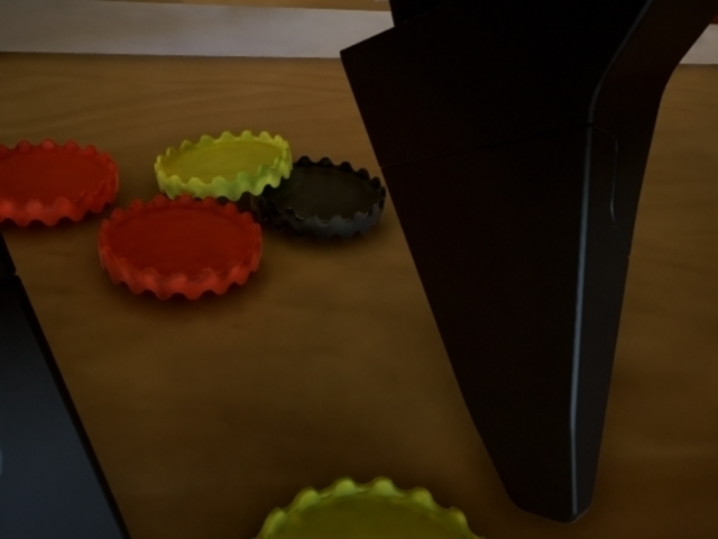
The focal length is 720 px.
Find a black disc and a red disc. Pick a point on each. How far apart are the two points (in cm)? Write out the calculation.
Black disc: at (333, 189), depth ≈ 17.2 cm
Red disc: at (168, 263), depth ≈ 13.7 cm
Offset across the image ≈ 3.5 cm
Depth offset = 17.2 − 13.7 = 3.5 cm
Straight-line distance = √(offset across the image² + depth offset²) = √(3.5² + 3.5²) = 4.9 cm
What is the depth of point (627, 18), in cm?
7.5
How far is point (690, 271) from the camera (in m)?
0.169
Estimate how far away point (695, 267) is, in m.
0.171
